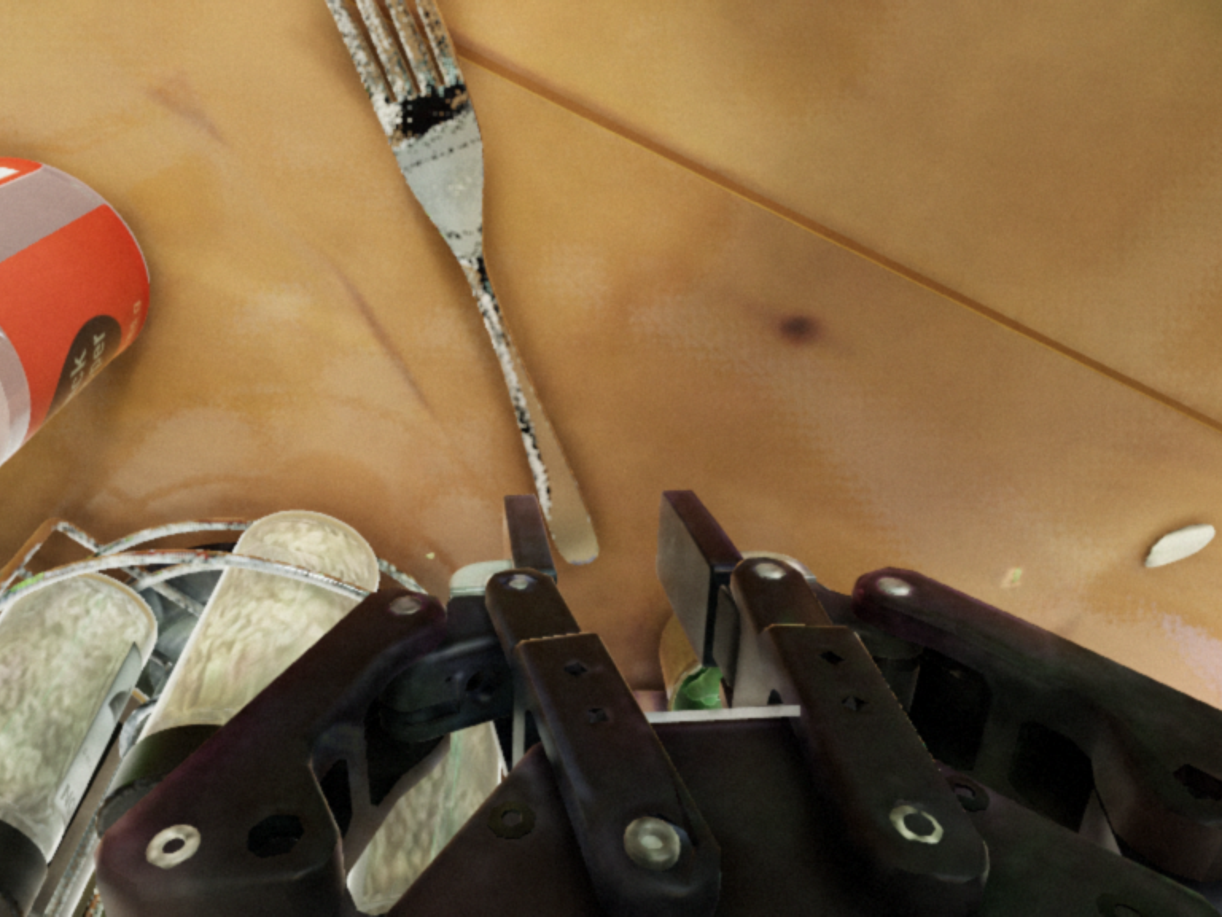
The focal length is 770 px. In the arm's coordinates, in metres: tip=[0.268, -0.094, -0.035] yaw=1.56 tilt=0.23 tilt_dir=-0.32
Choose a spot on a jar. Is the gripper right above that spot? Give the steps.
Jar: pixel (37, 704)
Where the gripper would land: (580, 409)
Error right in the picture: about -0.140 m
Error up in the picture: about -0.054 m
Picture right, in the arm's axes = (cos(yaw), sin(yaw)) = (cos(1.56), sin(1.56)) = (0.011, 1.000)
Picture up, in the arm's axes = (-sin(yaw), cos(yaw)) = (-1.000, 0.011)
Move = error right * picture right + error up * picture up = -0.140 * (0.011, 1.000) + (-0.054) * (-1.000, 0.011) = (0.052, -0.141) m
Target = tip + move = (0.268, -0.094) + (0.052, -0.141) = (0.320, -0.235) m
Distance to move = sqrt(0.052^2 + (-0.141)^2) = 0.150 m
Lined up (within 0.02 m)? 0.150 >= 0.02, so no
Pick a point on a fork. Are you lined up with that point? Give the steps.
Fork: pixel (424, 132)
Where the gripper would land: (580, 409)
Error right in the picture: about -0.042 m
Error up in the picture: about 0.074 m
Picture right, in the arm's axes = (cos(yaw), sin(yaw)) = (cos(1.56), sin(1.56)) = (0.011, 1.000)
Picture up, in the arm's axes = (-sin(yaw), cos(yaw)) = (-1.000, 0.011)
Move = error right * picture right + error up * picture up = -0.042 * (0.011, 1.000) + 0.074 * (-1.000, 0.011) = (-0.074, -0.041) m
Target = tip + move = (0.268, -0.094) + (-0.074, -0.041) = (0.194, -0.135) m
Distance to move = sqrt((-0.074)^2 + (-0.041)^2) = 0.085 m
Lined up (within 0.02 m)? 0.085 >= 0.02, so no
